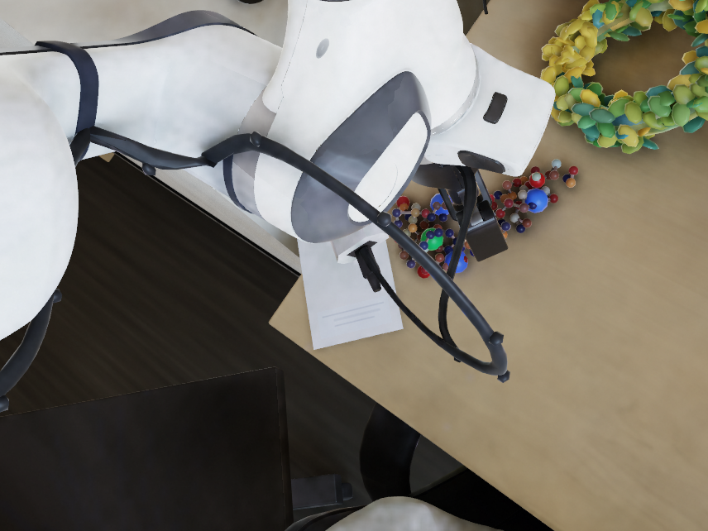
So how far is the yellow green ring seen at (611, 122) from the molecule model seen at (529, 198)? Answer: 9.6 cm
So how far is the spot at pixel (695, 238) from the spot at pixel (656, 169)? Answer: 7.3 cm
So how far is the spot at pixel (623, 409) from the spot at pixel (234, 340)? Answer: 112.1 cm
So how far is the spot at pixel (521, 420) from the spot at pixel (438, 74)? Answer: 34.8 cm
Depth-wise, which is further back, the molecule model seen at (529, 198) or the spot at pixel (438, 74)? Answer: the molecule model seen at (529, 198)
